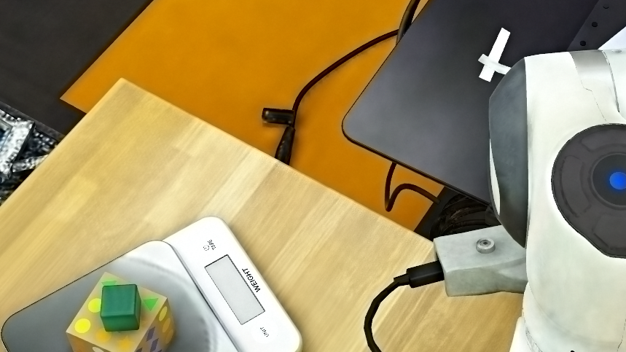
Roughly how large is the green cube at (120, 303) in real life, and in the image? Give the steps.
Physical span ≈ 3.4 cm
Opposite edges: (120, 284), (120, 330)
Apparent span = 330 − 284 = 46 px
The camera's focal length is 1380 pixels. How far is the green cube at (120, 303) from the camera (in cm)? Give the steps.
Distance = focal length × physical span ÷ apparent span = 1380 × 3.4 ÷ 46 = 102.0 cm
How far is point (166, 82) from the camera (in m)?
2.188
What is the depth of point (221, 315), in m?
1.101
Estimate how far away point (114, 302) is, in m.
1.011
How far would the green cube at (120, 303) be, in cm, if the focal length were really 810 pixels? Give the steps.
Distance = focal length × physical span ÷ apparent span = 810 × 3.4 ÷ 46 = 59.9 cm
